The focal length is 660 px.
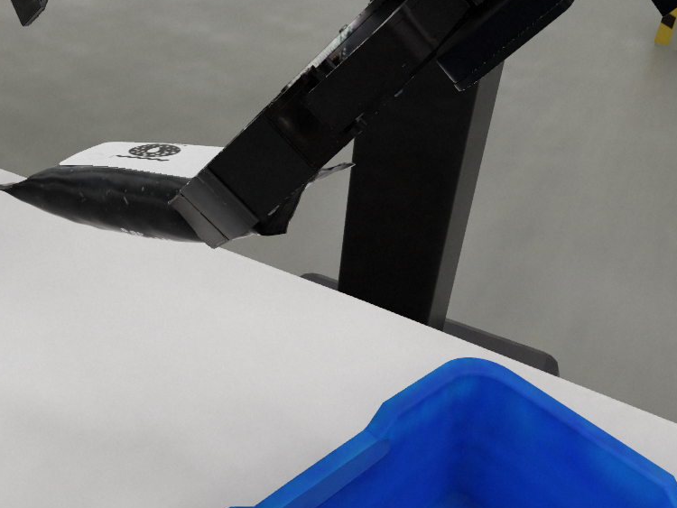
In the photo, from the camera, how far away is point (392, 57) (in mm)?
193

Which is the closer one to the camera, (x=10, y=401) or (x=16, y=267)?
(x=10, y=401)

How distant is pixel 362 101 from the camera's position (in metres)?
0.20

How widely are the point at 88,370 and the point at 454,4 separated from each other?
337 mm

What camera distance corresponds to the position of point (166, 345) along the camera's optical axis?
457 millimetres

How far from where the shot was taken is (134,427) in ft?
1.29

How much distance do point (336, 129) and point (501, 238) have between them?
203.4cm

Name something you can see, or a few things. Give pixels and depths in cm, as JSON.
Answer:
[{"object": "black packet", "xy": [134, 206], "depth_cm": 26.2}]

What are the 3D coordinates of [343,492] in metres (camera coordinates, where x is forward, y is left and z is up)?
(0.300, -0.002, -0.108)

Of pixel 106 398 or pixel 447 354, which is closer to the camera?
pixel 106 398

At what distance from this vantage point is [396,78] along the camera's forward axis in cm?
19.6

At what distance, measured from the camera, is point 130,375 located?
0.43 metres

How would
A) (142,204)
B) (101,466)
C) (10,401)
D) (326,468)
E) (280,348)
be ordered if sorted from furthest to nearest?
(280,348), (10,401), (101,466), (326,468), (142,204)

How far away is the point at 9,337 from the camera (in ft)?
1.47

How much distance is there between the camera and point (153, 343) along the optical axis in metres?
0.46

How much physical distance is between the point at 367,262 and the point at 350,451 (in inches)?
25.89

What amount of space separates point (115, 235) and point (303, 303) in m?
0.18

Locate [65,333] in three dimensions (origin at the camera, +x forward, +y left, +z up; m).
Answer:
(0.457, 0.189, -0.055)
